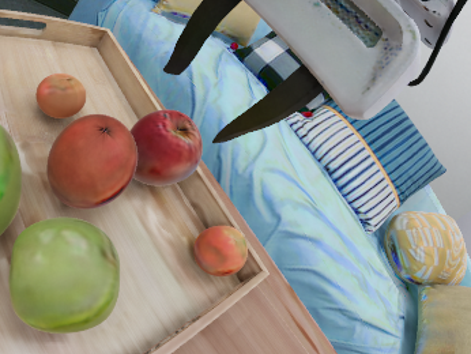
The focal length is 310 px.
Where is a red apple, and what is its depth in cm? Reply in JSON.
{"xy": [164, 165], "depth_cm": 27.5}
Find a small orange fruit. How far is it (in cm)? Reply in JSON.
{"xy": [55, 98], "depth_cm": 24.0}
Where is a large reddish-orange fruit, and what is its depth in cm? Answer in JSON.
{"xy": [108, 151], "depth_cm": 20.3}
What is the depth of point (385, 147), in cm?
85.5
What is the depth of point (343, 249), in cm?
65.2
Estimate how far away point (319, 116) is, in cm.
88.7
